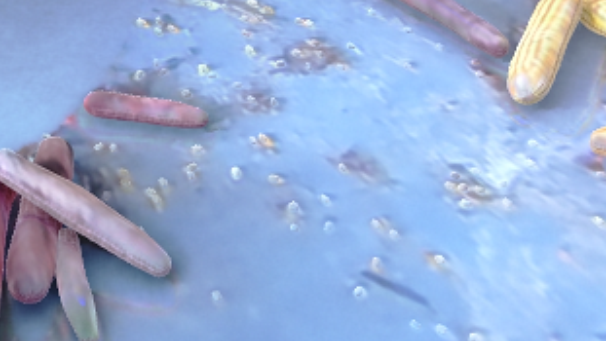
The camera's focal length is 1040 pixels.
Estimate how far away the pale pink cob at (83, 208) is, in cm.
85.3
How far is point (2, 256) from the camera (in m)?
0.837
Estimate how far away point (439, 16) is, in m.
1.060
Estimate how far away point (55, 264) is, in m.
0.837
